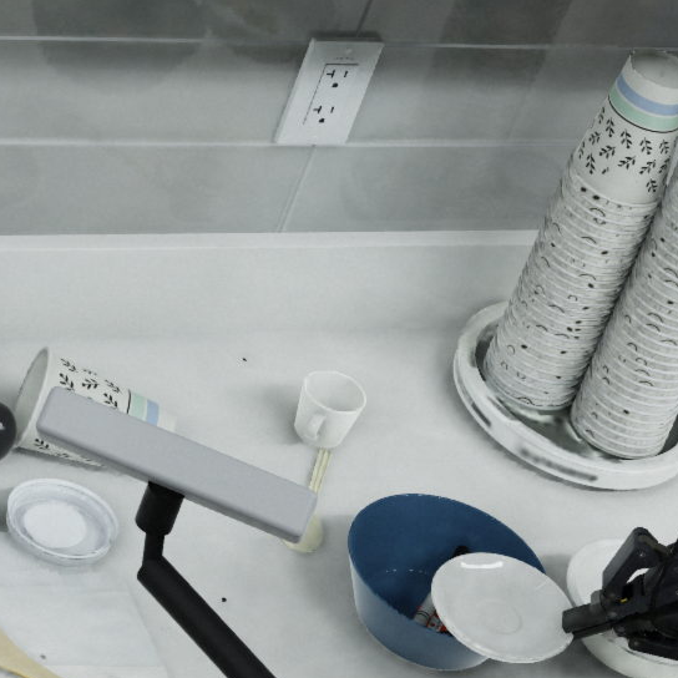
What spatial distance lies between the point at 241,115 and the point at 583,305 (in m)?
0.35

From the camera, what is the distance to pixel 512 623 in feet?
10.23

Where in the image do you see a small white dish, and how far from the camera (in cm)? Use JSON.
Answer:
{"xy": [484, 586], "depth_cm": 314.2}

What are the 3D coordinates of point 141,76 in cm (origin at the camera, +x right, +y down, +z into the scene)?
(-16.4, -21.8, 325.1)

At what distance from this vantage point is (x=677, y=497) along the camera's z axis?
3500mm

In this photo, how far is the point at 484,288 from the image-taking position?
3.57 m

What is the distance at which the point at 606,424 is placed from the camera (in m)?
3.46

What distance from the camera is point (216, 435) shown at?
3358 millimetres

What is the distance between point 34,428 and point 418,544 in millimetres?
341

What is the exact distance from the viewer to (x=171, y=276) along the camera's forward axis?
3.40 m

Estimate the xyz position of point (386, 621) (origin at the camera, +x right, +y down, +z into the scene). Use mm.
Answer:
(39, 229, 3169)

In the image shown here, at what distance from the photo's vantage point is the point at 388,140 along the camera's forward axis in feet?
11.22

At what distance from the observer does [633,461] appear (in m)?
3.46
